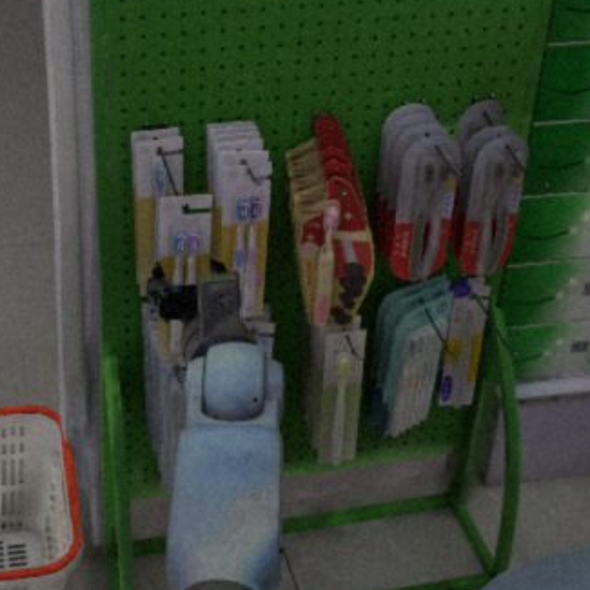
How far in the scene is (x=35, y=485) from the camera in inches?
77.69

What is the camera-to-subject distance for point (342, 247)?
1.557 m

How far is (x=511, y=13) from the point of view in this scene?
1.584 meters

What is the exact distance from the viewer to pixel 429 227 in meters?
1.642

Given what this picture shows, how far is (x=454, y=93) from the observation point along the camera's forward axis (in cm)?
163.4

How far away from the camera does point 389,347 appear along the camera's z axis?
5.883ft

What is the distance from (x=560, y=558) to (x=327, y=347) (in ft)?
3.128

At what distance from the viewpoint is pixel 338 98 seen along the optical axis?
5.211 ft

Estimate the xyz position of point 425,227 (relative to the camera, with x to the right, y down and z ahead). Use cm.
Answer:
(17.4, -9.1, 164.1)

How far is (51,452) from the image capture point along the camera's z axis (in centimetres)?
192.7

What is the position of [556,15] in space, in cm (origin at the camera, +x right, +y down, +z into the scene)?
(35.3, -37.9, 165.5)

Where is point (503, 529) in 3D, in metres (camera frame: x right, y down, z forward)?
(0.317, 0.356, 1.925)

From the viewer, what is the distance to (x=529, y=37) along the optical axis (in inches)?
63.55
